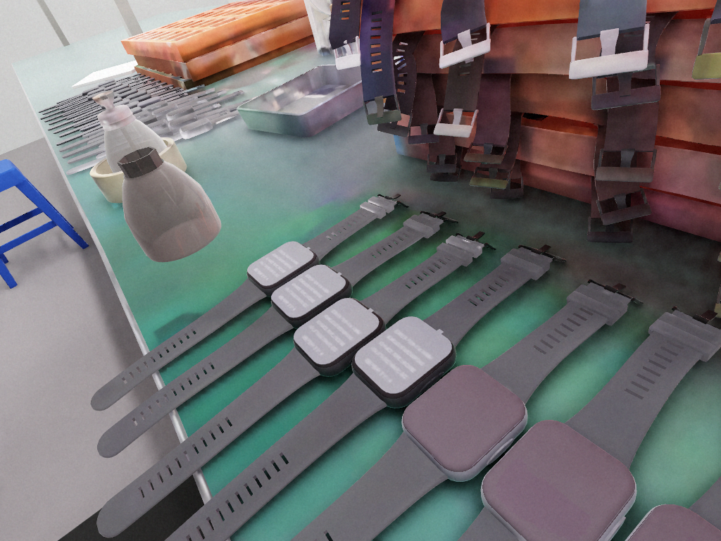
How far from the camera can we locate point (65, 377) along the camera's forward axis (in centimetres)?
145.4

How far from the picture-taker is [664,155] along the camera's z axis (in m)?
0.23

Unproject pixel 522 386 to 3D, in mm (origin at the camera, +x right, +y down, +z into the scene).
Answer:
(69, 49, 186)

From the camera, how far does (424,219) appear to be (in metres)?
0.30

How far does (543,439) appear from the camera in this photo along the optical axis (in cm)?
16.2

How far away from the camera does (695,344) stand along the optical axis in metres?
0.18

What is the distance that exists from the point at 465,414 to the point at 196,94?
2.652 ft

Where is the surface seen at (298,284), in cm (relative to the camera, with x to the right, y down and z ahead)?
(-3.8, 0.9, 27.1)

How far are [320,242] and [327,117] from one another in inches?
10.00

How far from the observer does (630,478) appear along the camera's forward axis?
0.15m

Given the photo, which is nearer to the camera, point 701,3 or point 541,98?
point 701,3

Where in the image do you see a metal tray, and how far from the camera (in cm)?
(281, 106), 61.3 cm

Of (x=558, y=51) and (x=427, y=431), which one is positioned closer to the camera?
(x=427, y=431)

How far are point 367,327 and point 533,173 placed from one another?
0.17m

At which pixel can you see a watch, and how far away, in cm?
(583, 452), 15.6 cm

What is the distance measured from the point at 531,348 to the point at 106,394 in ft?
0.76

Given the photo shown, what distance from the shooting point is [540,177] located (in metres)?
0.30

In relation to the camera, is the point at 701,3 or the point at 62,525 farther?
the point at 62,525

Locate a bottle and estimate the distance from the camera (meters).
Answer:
(153, 184), 0.329 meters

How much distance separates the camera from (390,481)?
170 mm
